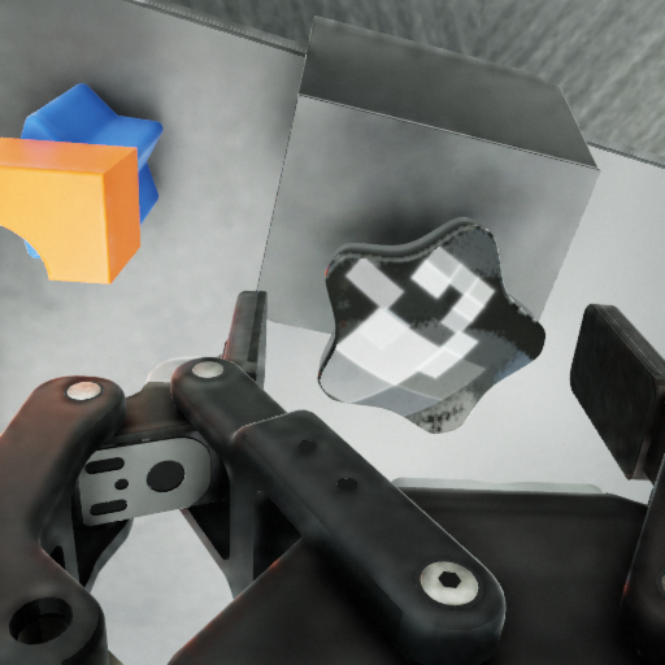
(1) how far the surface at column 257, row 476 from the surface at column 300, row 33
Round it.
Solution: Just about 39 inches.
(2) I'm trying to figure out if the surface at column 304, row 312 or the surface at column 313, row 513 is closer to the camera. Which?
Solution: That's the surface at column 313, row 513.
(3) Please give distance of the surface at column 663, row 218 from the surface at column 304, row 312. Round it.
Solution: It's about 5 inches.
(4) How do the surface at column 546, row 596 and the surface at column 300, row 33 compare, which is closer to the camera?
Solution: The nearer one is the surface at column 546, row 596.
